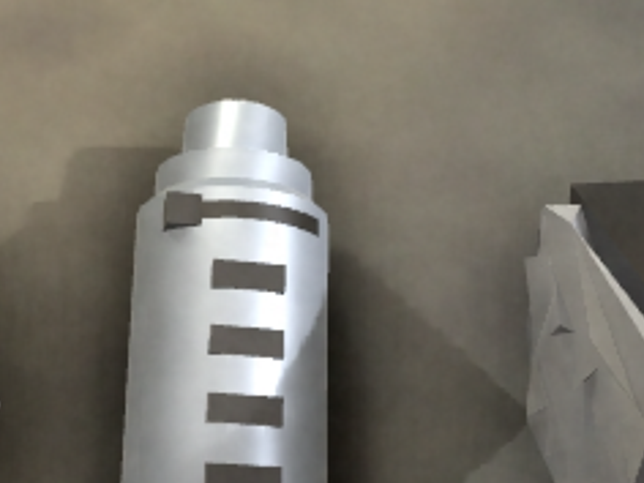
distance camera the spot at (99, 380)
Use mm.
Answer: It's roughly 82 millimetres from the lens.
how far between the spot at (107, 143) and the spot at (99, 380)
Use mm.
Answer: Roughly 17 millimetres.
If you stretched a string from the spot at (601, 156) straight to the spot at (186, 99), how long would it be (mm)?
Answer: approx 30 millimetres
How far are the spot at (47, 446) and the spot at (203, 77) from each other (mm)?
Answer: The distance is about 29 millimetres.
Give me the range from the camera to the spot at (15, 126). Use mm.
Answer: It's 86 millimetres away.
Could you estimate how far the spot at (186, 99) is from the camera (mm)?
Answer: 87 millimetres, roughly.
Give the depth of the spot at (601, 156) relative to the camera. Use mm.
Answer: Looks like 88 millimetres.
